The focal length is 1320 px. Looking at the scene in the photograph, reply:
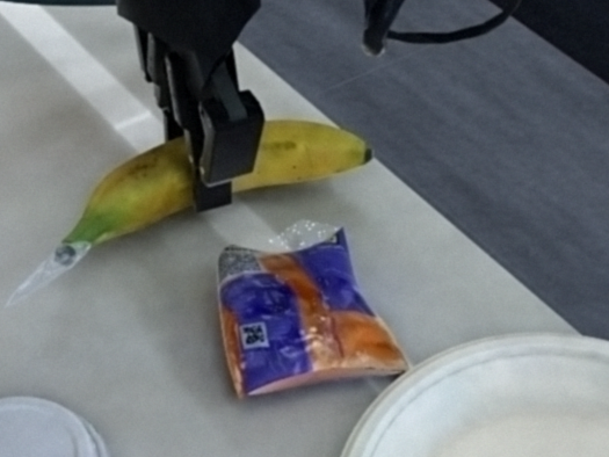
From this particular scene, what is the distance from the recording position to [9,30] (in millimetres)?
899

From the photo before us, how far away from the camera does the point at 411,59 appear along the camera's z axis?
2.346 meters

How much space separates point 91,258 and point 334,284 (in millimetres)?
146

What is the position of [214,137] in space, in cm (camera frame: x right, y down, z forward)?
(-4.5, -4.6, 66.4)

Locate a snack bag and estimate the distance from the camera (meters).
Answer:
(302, 335), 0.661 meters

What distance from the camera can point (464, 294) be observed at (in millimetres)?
733

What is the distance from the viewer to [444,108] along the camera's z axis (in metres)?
2.247

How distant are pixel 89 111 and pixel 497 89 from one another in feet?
5.036

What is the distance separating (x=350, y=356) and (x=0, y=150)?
0.902 ft

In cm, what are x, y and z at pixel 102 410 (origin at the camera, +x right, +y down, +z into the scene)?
(-10.0, 9.0, 66.9)

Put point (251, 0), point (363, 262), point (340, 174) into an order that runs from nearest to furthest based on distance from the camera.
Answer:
point (251, 0) → point (363, 262) → point (340, 174)

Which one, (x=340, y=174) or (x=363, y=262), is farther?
(x=340, y=174)

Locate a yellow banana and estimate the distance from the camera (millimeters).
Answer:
(164,183), 737 millimeters

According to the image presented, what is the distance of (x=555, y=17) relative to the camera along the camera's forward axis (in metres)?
2.460

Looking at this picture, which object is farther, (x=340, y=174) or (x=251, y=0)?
(x=340, y=174)

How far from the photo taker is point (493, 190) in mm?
2097

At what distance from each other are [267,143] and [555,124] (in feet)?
5.048

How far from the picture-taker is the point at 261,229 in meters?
0.766

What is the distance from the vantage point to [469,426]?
2.176ft
